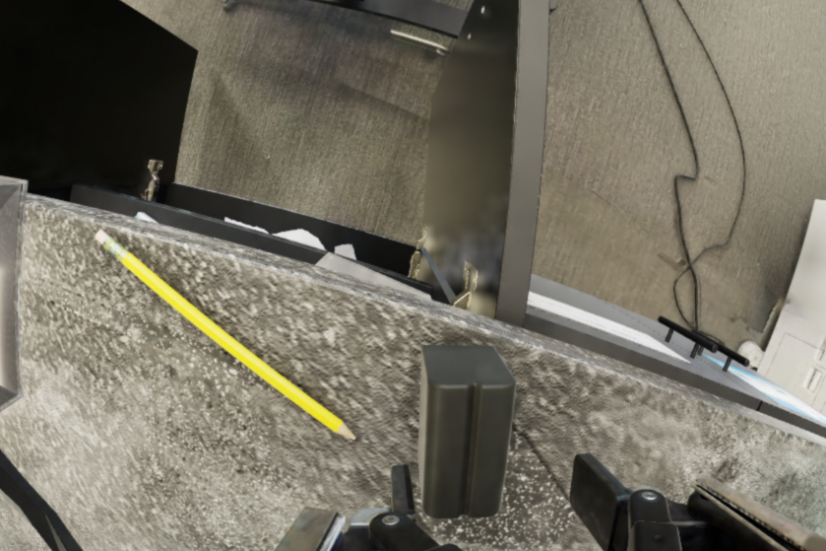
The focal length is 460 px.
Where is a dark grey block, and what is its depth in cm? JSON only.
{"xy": [458, 398], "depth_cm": 18.8}
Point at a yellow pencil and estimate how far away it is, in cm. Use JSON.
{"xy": [226, 344], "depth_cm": 23.5}
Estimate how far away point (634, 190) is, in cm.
99.9
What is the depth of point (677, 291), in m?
1.08
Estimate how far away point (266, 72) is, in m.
0.93
